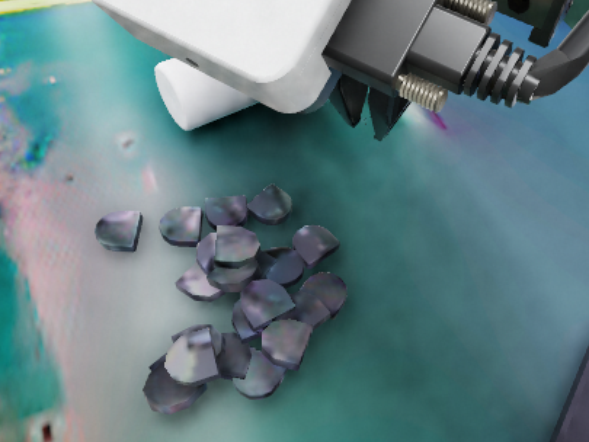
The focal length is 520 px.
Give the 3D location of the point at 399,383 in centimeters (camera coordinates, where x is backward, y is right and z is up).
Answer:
(-19.6, 4.1, -6.4)

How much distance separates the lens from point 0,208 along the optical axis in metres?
0.241

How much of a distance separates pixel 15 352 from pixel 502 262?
0.204m

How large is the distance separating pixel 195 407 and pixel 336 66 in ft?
0.462

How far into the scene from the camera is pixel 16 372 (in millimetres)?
198

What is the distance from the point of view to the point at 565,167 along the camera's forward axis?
264 mm

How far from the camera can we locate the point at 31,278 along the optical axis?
0.221m

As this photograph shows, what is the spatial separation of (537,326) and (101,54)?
0.263 m

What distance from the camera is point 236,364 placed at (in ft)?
0.638

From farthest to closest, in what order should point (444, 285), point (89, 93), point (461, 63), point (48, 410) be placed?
point (89, 93)
point (444, 285)
point (48, 410)
point (461, 63)

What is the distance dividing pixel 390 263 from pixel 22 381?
0.493 ft

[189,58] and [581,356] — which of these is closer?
[189,58]

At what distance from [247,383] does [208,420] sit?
19 millimetres

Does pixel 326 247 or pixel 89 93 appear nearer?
pixel 326 247

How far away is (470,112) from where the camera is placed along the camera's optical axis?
0.286 m

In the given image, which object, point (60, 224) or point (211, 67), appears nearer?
point (211, 67)

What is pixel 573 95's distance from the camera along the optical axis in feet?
0.977

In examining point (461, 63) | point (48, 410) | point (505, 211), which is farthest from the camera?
point (505, 211)

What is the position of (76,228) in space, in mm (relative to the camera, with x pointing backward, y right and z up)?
(-235, -93, -4)

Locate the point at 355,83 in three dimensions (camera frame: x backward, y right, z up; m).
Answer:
(-0.198, 0.024, 0.051)

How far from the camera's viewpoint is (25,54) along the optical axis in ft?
0.978

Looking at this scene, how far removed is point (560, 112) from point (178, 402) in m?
0.255

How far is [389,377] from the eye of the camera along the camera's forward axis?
19.8cm
